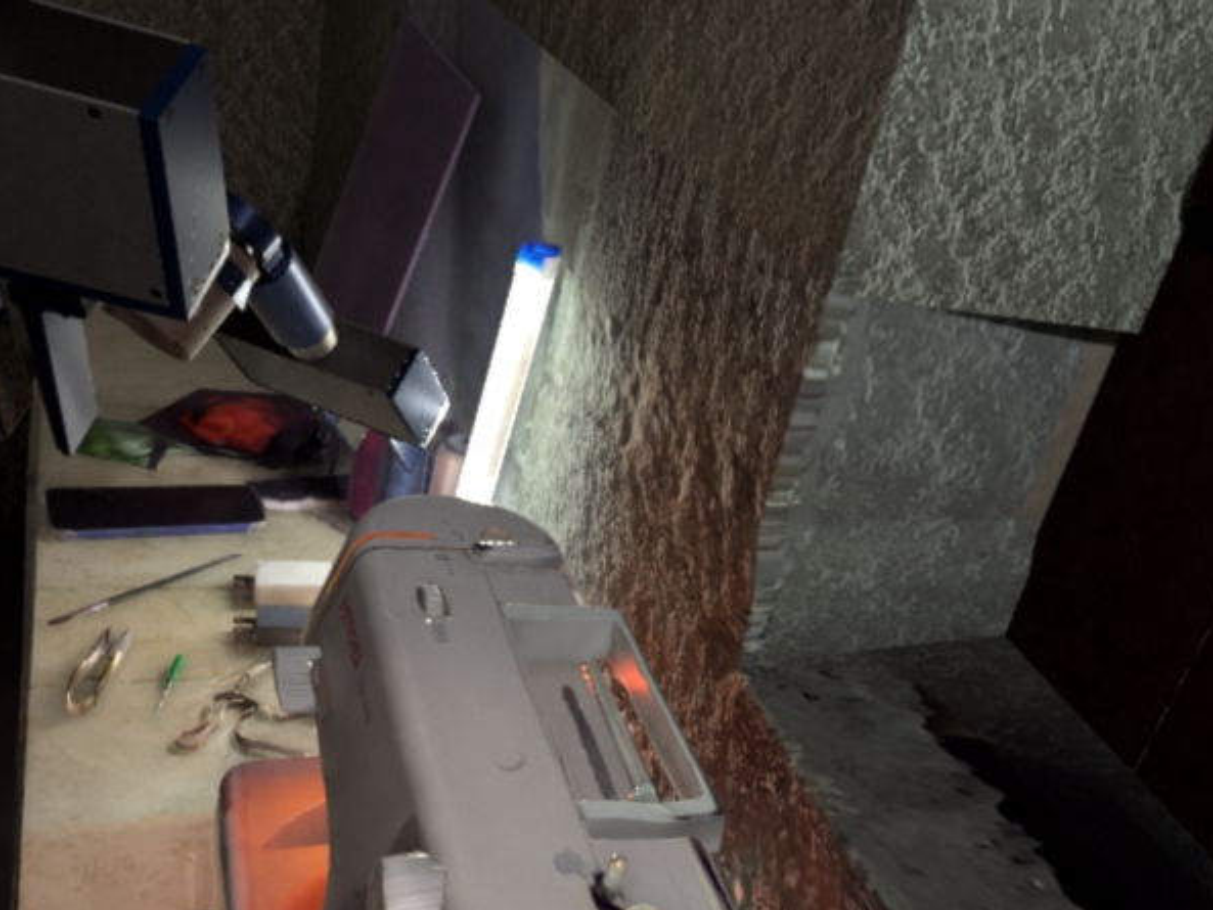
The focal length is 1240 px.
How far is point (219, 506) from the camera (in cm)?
110.2
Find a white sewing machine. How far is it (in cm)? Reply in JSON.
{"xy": [397, 892], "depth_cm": 43.9}
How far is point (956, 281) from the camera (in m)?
0.651
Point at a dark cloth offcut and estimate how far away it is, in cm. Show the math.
Location: (285, 448)
Endpoints: (166, 405), (310, 441)
Span in the image = √((310 - 166)² + (441 - 405)²) = 148 px
Real span ≈ 15.4 cm
Distance = focal length · real span / span in the image = 1240 · 15.4 / 148 = 129.0 cm
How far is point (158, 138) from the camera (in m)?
0.381
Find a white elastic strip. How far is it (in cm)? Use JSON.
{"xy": [260, 745], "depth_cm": 86.7}
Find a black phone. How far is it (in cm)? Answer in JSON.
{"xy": [119, 504], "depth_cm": 106.5}
